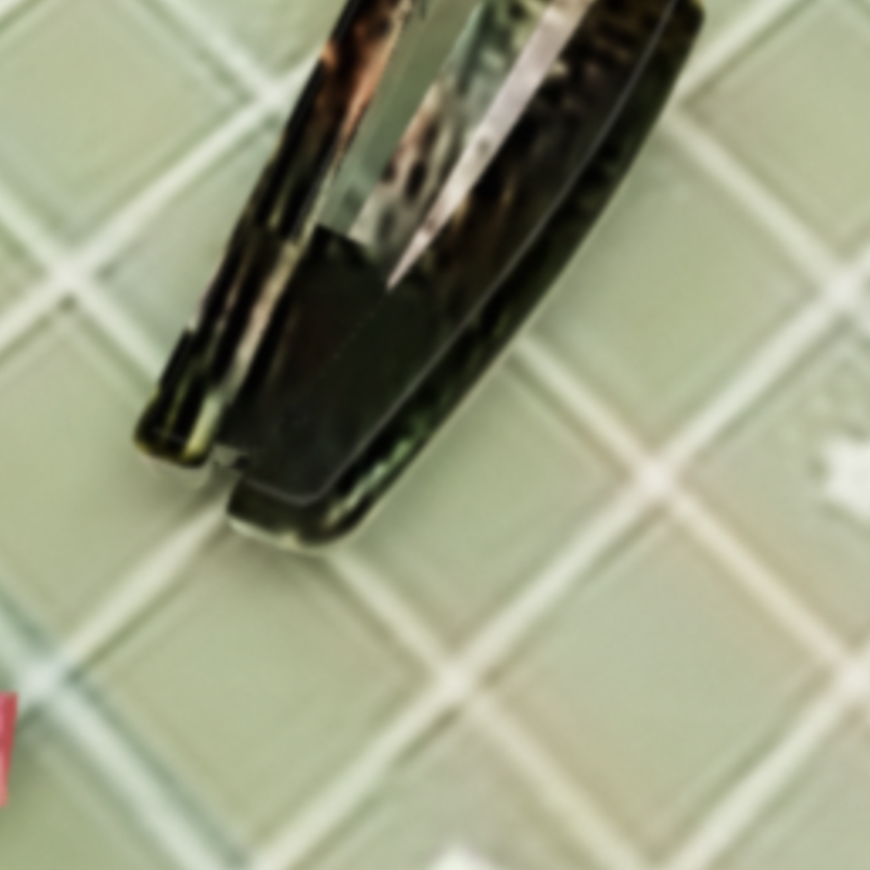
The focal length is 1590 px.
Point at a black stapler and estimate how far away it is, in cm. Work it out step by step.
Location: (322, 402)
Edge pixels: (273, 151), (556, 292)
Apparent span = sqrt((556 - 273)**2 + (292 - 151)**2) = 316 px
Actual span ~ 5.1 cm
Depth = focal length * actual span / apparent span = 1590 * 5.1 / 316 = 25.7 cm
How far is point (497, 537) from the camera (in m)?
0.271
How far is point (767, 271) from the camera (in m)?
0.287
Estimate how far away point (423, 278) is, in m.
0.252
